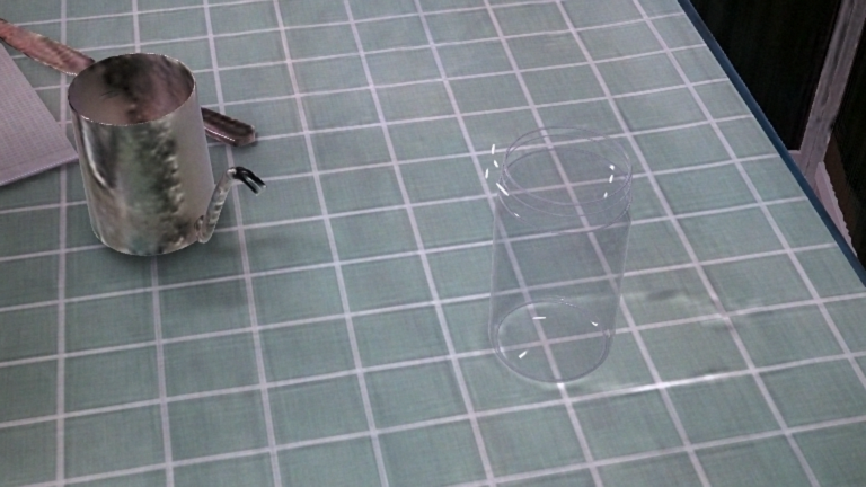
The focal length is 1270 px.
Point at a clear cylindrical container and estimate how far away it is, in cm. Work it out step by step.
Location: (573, 310)
Opposite edges: (492, 250), (626, 257)
Apparent span = √((626 - 492)² + (257 - 250)²) = 134 px
Physical span ≈ 6.0 cm
Distance from the camera = focal length × physical span / apparent span = 1270 × 6.0 / 134 = 56.9 cm
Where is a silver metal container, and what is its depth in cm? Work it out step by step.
Location: (132, 153)
Opposite edges: (87, 66), (202, 242)
Apparent span = √((202 - 87)² + (242 - 66)²) = 210 px
Physical span ≈ 10.9 cm
Distance from the camera = focal length × physical span / apparent span = 1270 × 10.9 / 210 = 65.9 cm
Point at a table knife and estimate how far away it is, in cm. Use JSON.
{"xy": [37, 47], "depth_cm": 82.2}
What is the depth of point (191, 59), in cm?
81.7
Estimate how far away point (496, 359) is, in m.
0.62
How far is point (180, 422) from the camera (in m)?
0.59
